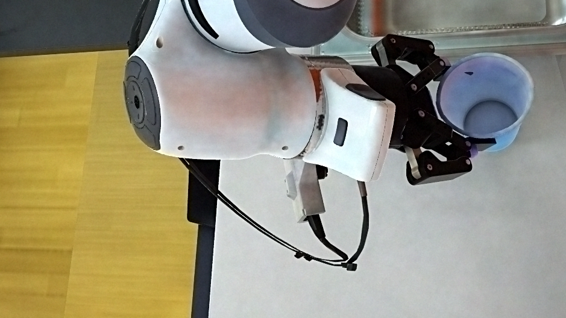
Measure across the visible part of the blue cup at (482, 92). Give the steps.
Actual span ~ 8.4 cm
Edge pixels: (447, 69), (523, 120)
Apparent span = sqrt((523 - 447)**2 + (120 - 69)**2) = 92 px
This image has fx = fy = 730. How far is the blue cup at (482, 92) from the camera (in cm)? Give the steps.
Distance = focal length * actual span / apparent span = 730 * 8.4 / 92 = 66.7 cm
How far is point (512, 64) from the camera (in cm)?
68.4
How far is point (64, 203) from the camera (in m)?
1.968
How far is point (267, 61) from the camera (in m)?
0.565
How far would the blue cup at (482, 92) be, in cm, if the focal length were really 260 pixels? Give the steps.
Distance = focal length * actual span / apparent span = 260 * 8.4 / 92 = 23.7 cm
